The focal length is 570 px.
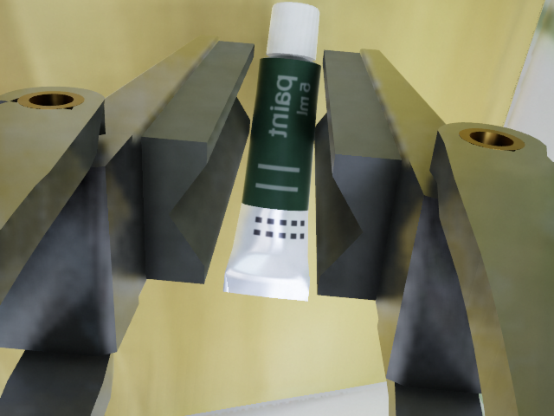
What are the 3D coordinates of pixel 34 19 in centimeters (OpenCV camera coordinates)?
(-7.3, -5.6, 17.0)

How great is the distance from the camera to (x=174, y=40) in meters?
0.18

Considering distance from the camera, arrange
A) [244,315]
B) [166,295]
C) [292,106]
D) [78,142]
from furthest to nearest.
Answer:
[244,315], [166,295], [292,106], [78,142]

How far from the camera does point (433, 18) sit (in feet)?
0.65

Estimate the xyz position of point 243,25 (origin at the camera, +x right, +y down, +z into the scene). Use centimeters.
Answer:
(-1.1, -5.9, 18.5)

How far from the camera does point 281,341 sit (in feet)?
1.00

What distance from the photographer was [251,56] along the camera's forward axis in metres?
0.11

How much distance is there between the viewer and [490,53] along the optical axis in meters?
0.21

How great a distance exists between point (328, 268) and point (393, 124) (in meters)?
0.02

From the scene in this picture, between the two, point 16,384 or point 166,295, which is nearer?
point 16,384

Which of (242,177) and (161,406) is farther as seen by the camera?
(161,406)

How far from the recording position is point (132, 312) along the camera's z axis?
67 millimetres

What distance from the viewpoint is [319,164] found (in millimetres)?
103

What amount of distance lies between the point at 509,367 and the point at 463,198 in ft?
0.06

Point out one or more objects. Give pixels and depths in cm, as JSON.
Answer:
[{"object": "dark green paint tube", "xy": [265, 215], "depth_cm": 12.2}]

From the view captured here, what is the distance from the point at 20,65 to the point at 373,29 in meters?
0.12

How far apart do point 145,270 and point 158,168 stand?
0.01m

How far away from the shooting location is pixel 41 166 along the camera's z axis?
1.59 inches
